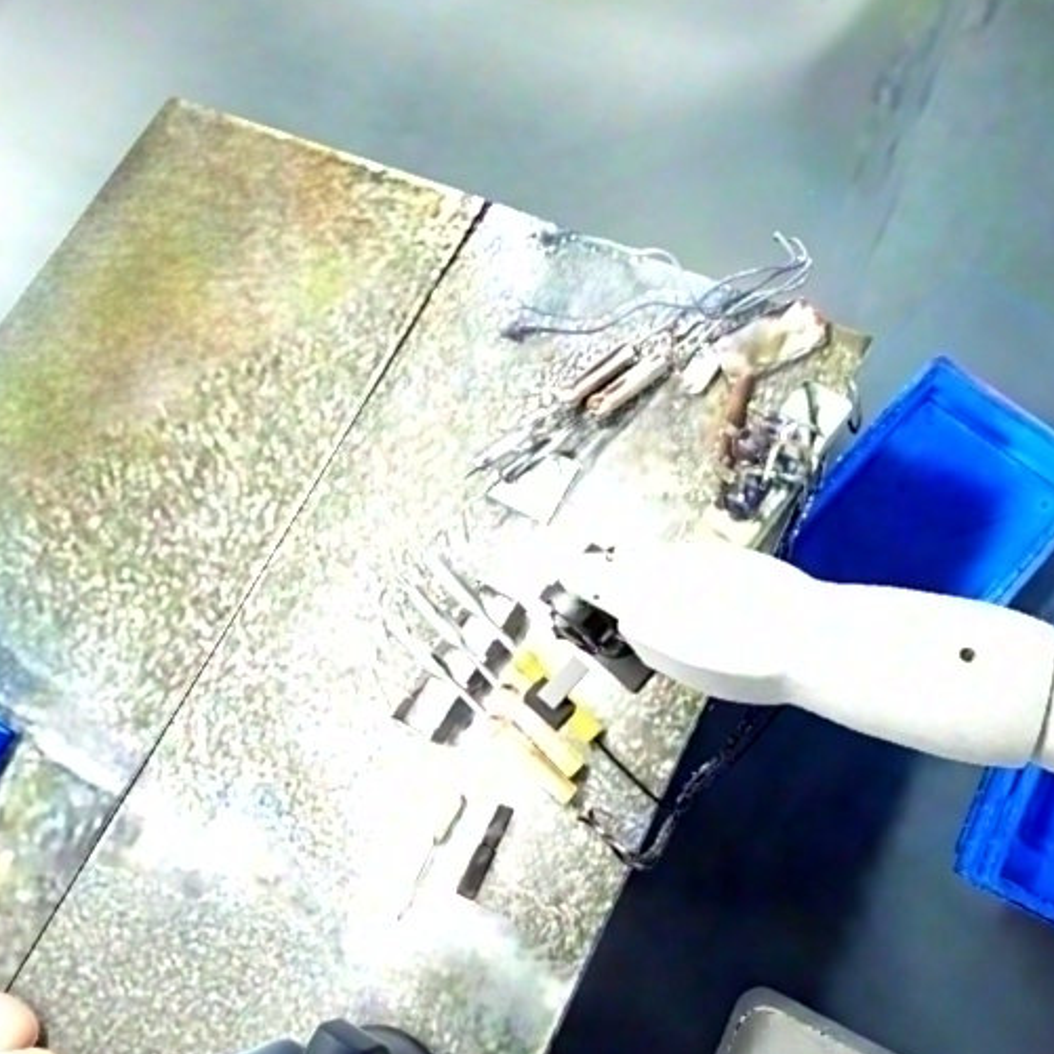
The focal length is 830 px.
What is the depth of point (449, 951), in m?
0.894
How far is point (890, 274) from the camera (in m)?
1.939
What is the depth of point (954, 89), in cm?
207.3
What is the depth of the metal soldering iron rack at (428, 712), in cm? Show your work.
True size ≈ 7.0 cm
Edge pixels: (404, 691), (456, 724)
Apparent size = √((456 − 404)² + (724 − 691)²) = 62 px
Depth = focal length × true size ÷ apparent size = 830 × 7.0 ÷ 62 = 93.7 cm
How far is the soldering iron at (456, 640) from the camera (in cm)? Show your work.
True size ≈ 32.4 cm
Edge pixels: (383, 563), (578, 769)
Apparent size = √((578 − 383)² + (769 − 563)²) = 284 px
Depth = focal length × true size ÷ apparent size = 830 × 32.4 ÷ 284 = 94.7 cm
